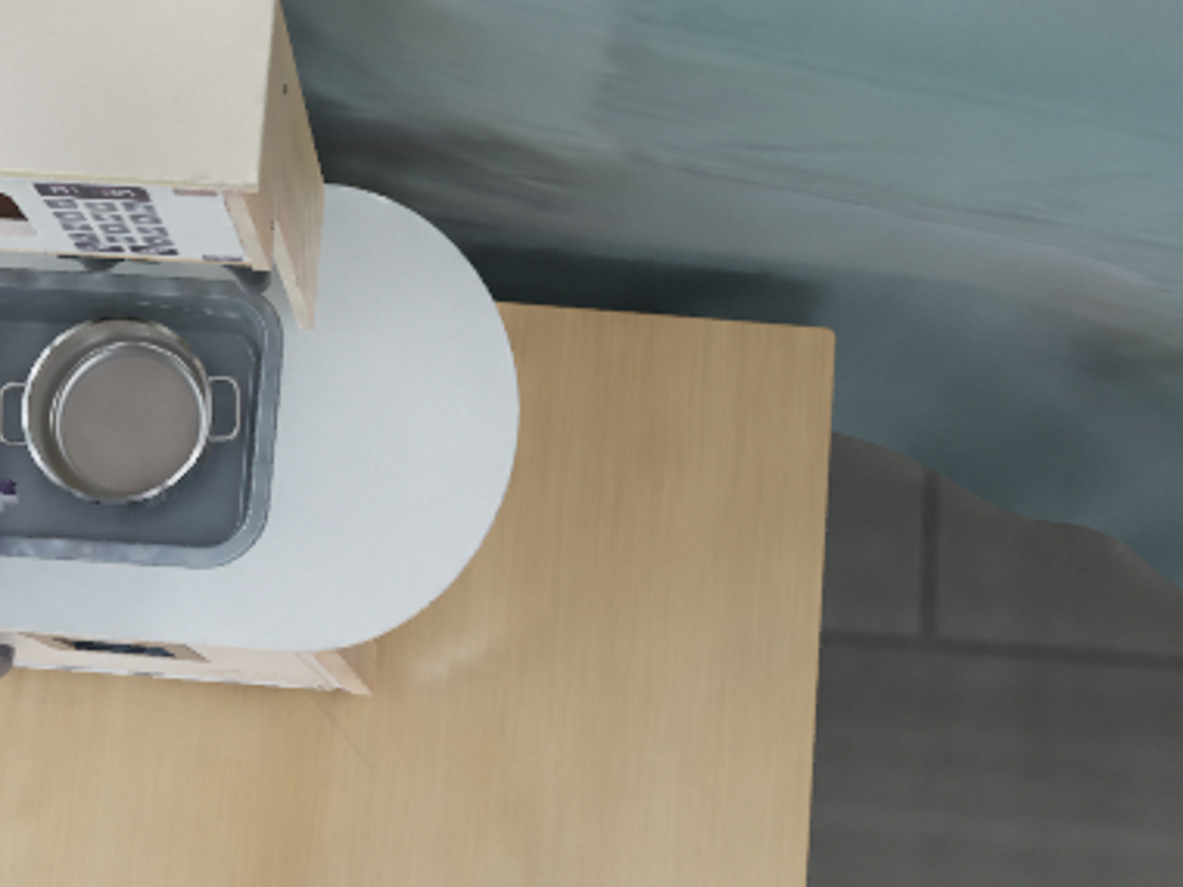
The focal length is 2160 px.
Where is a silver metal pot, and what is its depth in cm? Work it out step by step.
Pixel: (119, 387)
Edge pixels: (44, 352), (196, 472)
Apparent span = sqrt((196 - 44)**2 + (472 - 352)**2) = 194 px
True span ~ 12.4 cm
Distance = focal length * true span / apparent span = 2160 * 12.4 / 194 = 138.1 cm
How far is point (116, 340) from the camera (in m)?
1.423
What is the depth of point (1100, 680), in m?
2.475
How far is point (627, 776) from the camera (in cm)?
176.1
